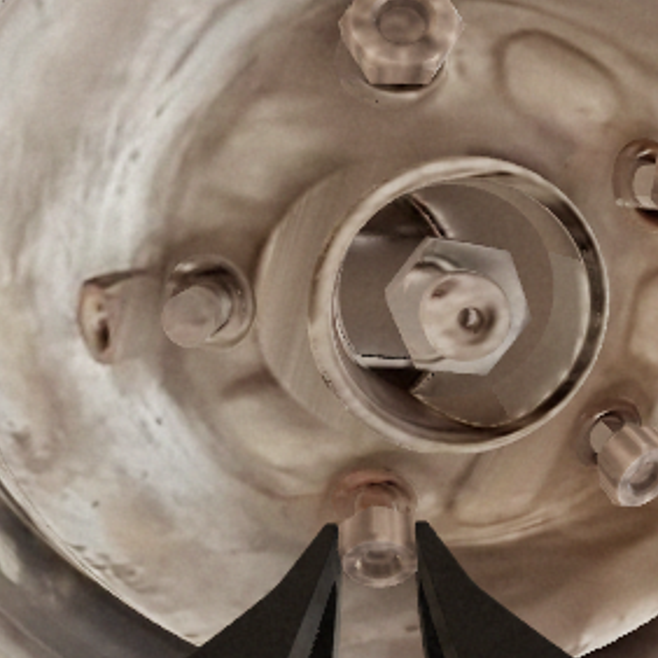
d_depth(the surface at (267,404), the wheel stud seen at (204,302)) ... 2.1 centimetres
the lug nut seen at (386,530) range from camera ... 9.1 centimetres
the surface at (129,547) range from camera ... 9.6 centimetres
